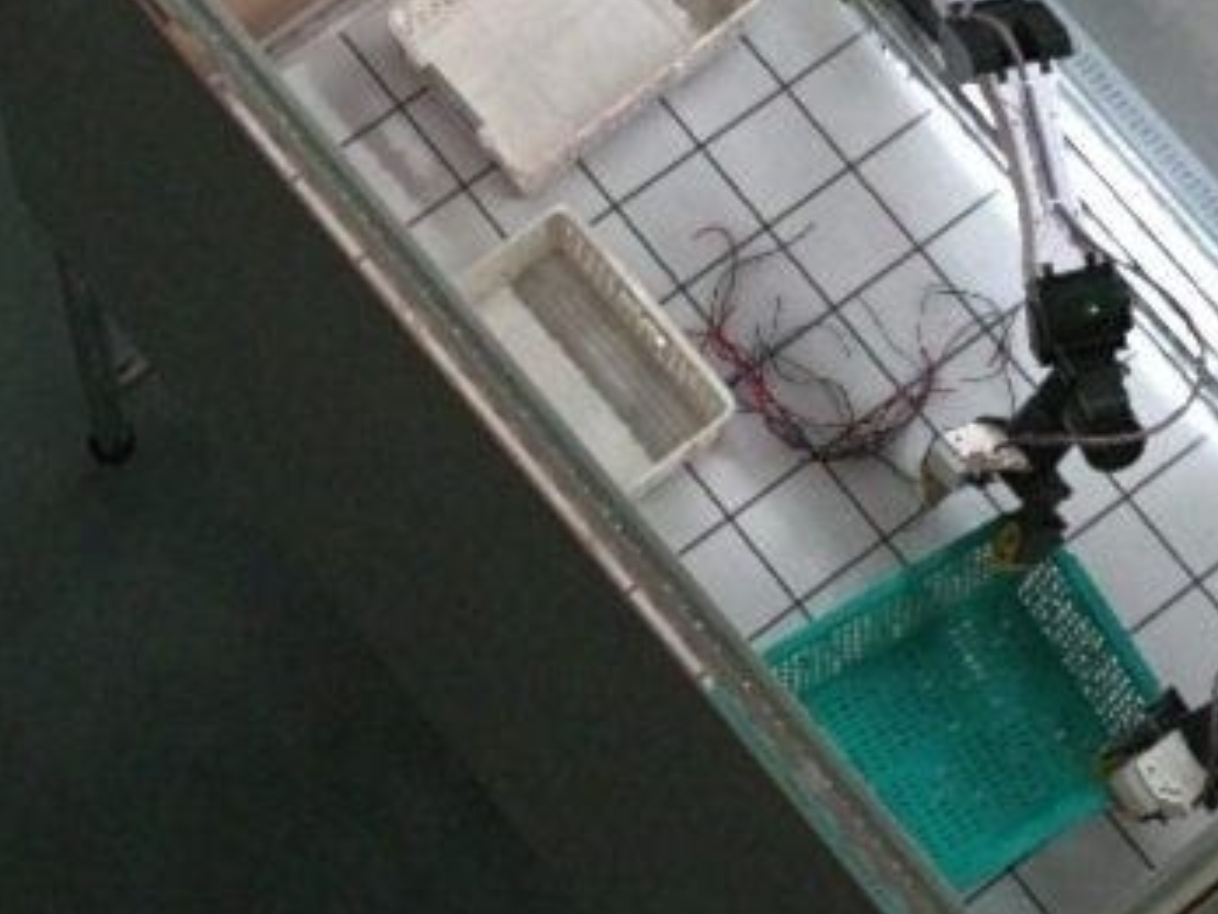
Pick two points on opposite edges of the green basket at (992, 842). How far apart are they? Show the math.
Real size ≈ 26.6 cm
Edges: (896, 572), (1067, 829)
Apparent size = √((1067 − 896)² + (829 − 572)²) = 309 px
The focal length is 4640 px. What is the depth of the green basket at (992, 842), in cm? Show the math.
Depth = focal length × real size / apparent size = 4640 × 26.6 / 309 = 399.4 cm
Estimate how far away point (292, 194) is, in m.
3.302
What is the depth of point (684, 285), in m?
4.264
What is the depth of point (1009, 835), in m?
4.052
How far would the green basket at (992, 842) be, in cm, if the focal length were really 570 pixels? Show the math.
Depth = focal length × real size / apparent size = 570 × 26.6 / 309 = 49.1 cm
